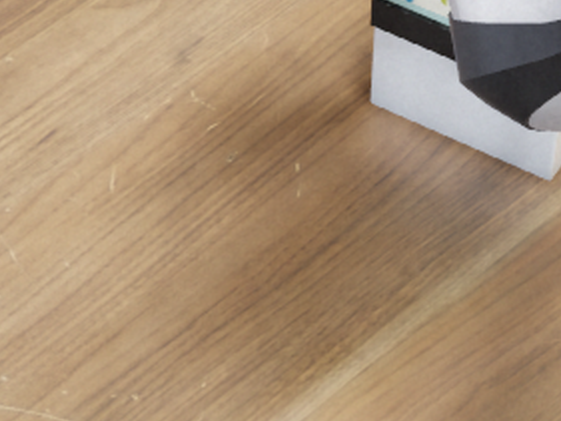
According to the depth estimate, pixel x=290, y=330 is 1.168 meters from the camera.
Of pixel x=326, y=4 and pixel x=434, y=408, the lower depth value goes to pixel x=434, y=408.
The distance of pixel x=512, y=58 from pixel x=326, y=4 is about 0.507 meters.
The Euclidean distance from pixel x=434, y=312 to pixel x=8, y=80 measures 0.273 meters.
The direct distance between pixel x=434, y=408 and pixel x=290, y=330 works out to 0.084 meters.
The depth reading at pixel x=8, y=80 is 1.275 meters.
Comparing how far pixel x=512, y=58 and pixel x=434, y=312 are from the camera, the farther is pixel x=434, y=312.
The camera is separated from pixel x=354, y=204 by 1.221 meters.
